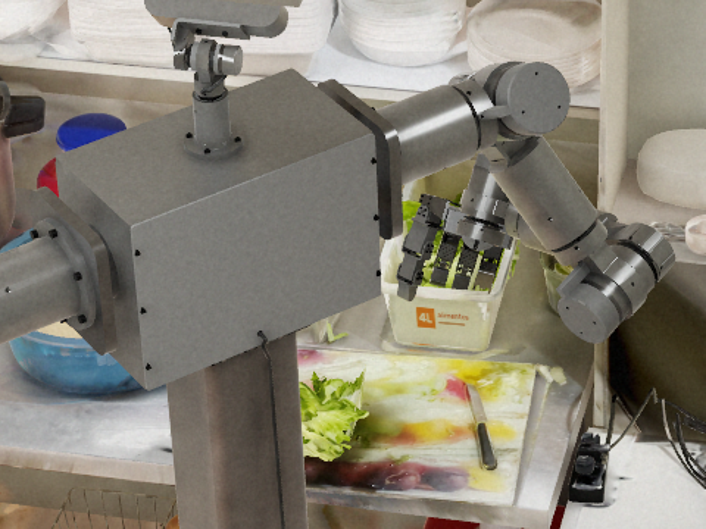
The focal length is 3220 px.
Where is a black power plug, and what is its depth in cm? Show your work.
Location: (587, 469)
Edge pixels: (572, 465), (608, 471)
Size in the image = sqrt((608 - 572)^2 + (471 - 465)^2) = 36 px
Physical size ≈ 5.1 cm
Depth = focal length * physical size / size in the image = 3220 * 5.1 / 36 = 456.2 cm
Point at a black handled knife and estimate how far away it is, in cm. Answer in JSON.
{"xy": [474, 403], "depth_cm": 440.4}
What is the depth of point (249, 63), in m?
4.430
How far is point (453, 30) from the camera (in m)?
4.423
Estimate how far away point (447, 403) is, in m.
4.414
